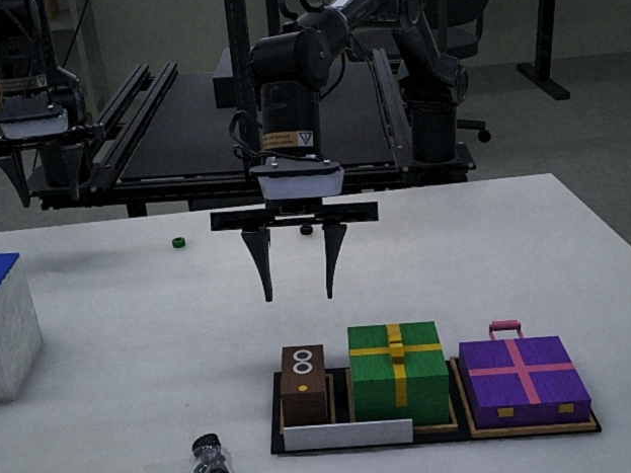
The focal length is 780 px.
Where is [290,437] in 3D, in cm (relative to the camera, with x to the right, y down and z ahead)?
(-2.4, 18.7, 72.3)

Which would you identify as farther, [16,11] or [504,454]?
[16,11]

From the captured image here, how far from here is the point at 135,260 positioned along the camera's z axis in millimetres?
1099

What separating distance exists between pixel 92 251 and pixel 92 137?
0.201 metres

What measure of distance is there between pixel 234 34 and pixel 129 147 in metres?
0.384

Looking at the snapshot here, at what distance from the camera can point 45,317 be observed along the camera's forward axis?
38.60 inches

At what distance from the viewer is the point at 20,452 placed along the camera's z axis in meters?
0.762

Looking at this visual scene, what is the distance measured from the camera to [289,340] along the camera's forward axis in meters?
0.899

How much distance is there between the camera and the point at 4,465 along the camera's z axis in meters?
0.747

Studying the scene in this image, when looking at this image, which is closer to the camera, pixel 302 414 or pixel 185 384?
pixel 302 414

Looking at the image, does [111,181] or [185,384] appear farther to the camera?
[111,181]

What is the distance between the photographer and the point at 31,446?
769mm

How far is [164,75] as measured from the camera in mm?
1881

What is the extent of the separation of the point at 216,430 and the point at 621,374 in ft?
1.379

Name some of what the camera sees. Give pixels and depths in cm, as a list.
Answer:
- case (554,387): 74.0 cm
- tray (393,431): 72.3 cm
- wooden box (307,384): 74.1 cm
- cube (382,350): 75.6 cm

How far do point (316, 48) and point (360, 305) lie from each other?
1.118 feet

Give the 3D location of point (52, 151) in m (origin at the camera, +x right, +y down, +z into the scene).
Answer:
(-0.413, -0.133, 1.220)

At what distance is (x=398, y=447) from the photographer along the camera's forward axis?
2.403ft
